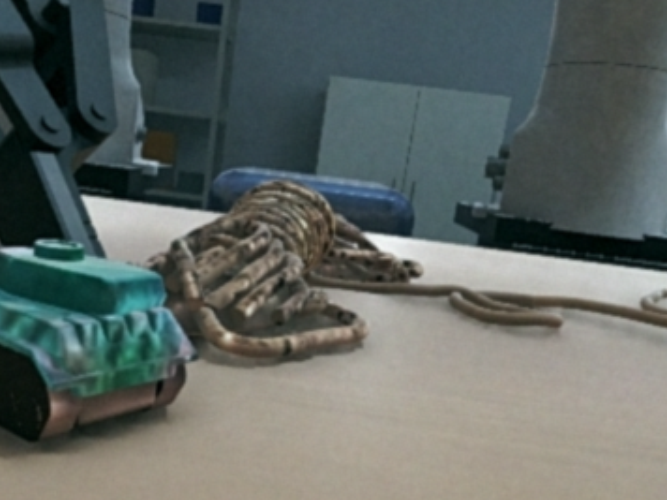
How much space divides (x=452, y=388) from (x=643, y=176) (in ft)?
1.800

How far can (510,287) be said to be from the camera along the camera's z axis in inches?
14.99

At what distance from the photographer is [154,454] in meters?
0.117

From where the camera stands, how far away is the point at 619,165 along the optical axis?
665mm

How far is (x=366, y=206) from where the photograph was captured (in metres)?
0.726

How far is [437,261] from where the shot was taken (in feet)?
1.475

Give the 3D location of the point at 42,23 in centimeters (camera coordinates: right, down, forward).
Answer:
(-8.1, -6.1, 19.9)

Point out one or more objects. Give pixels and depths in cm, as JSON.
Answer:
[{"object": "small green toy tank", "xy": [62, 338], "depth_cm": 11.2}]

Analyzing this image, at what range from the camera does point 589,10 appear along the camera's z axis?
670mm

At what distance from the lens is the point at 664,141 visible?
0.689m

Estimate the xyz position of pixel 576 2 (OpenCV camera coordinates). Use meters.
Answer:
(0.199, -0.203, 0.680)

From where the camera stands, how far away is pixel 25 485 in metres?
0.098
